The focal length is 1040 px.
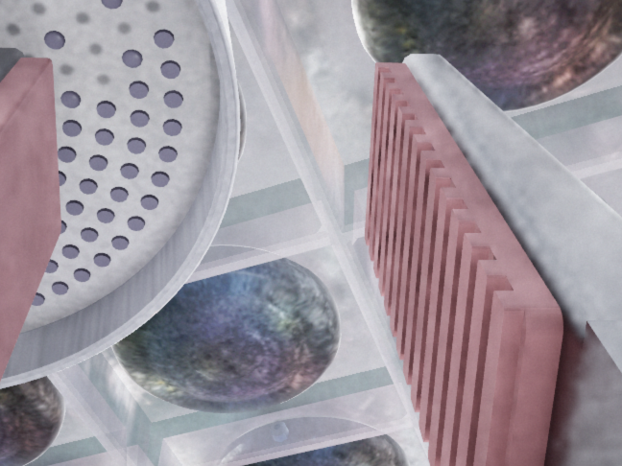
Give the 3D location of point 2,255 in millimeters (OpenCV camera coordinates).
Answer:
(-25, 2, 82)

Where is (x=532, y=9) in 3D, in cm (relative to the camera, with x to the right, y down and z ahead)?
(3.2, -3.3, 15.3)

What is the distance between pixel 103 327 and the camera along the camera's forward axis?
6.24 inches

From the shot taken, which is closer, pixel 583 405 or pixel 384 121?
pixel 583 405

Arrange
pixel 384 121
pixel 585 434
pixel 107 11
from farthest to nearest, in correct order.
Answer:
pixel 107 11, pixel 384 121, pixel 585 434

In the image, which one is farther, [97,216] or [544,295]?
[97,216]

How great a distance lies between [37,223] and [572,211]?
5.2cm

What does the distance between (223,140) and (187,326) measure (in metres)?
0.072

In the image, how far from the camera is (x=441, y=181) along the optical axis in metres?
0.074

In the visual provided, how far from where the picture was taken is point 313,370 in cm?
21.0

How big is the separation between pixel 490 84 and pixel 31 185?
0.295ft

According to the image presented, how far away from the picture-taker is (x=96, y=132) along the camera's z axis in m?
0.141

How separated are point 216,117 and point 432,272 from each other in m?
0.070

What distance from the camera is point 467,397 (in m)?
0.064

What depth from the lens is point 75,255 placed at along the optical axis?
156 mm

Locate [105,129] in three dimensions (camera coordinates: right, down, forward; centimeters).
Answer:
(-2.8, -1.4, 14.1)

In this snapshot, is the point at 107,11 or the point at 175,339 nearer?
the point at 107,11

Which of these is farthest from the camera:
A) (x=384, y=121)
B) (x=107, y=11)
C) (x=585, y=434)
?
(x=107, y=11)

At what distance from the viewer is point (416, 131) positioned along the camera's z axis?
3.36 inches

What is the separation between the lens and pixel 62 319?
6.52 inches

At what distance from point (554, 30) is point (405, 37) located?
2.2 centimetres

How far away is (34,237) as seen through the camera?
0.314ft
